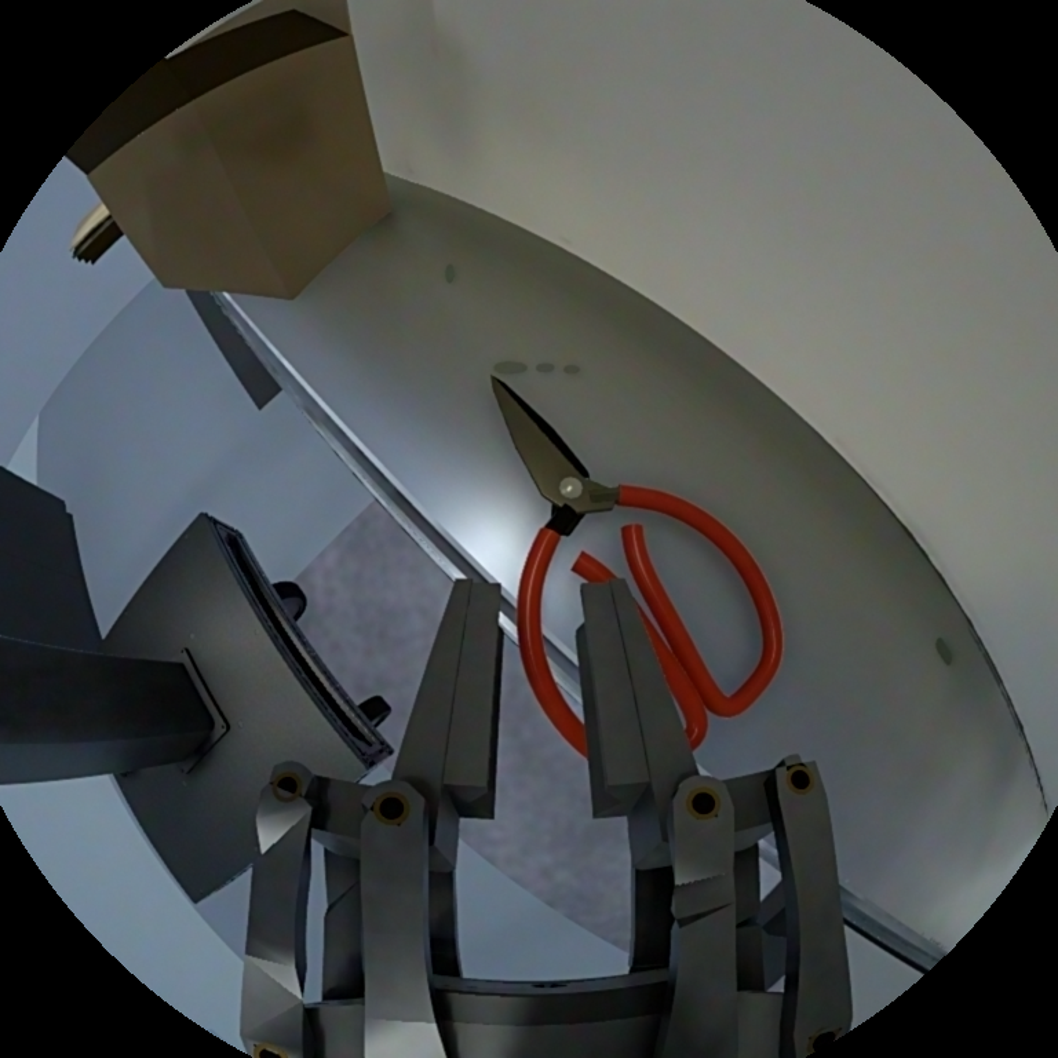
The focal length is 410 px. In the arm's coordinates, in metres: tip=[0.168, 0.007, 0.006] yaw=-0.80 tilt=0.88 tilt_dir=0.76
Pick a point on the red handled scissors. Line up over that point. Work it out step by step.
Red handled scissors: at (566, 484)
Where the gripper would land: (538, 621)
Offset right in the image ≈ 0.010 m
Offset up in the image ≈ 0.046 m
Image right, in the arm's axes = (cos(yaw), sin(yaw)) = (cos(-0.80), sin(-0.80)) = (0.697, -0.717)
Image up, in the arm's axes = (-sin(yaw), cos(yaw)) = (0.717, 0.697)
Move = offset right × image right + offset up × image up = 0.010 × (0.697, -0.717) + 0.046 × (0.717, 0.697) = (0.040, 0.025) m
Goal = tip + move = (0.168, 0.007) + (0.040, 0.025) = (0.208, 0.032) m
Distance to move = √(0.040² + 0.025²) = 0.047 m
Lined up to begin with (within 0.02 m)? 0.047 ≥ 0.02, so no
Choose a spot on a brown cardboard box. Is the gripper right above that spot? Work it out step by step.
Brown cardboard box: at (237, 183)
Where the gripper would land: (538, 621)
Offset right in the image ≈ -0.138 m
Offset up in the image ≈ 0.173 m
Image right, in the arm's axes = (cos(yaw), sin(yaw)) = (cos(-0.80), sin(-0.80)) = (0.697, -0.717)
Image up, in the arm's axes = (-sin(yaw), cos(yaw)) = (0.717, 0.697)
Move = offset right × image right + offset up × image up = -0.138 × (0.697, -0.717) + 0.173 × (0.717, 0.697) = (0.028, 0.220) m
Goal = tip + move = (0.168, 0.007) + (0.028, 0.220) = (0.196, 0.227) m
Distance to move = √(0.028² + 0.220²) = 0.222 m
Lined up (within 0.02 m)? 0.222 ≥ 0.02, so no
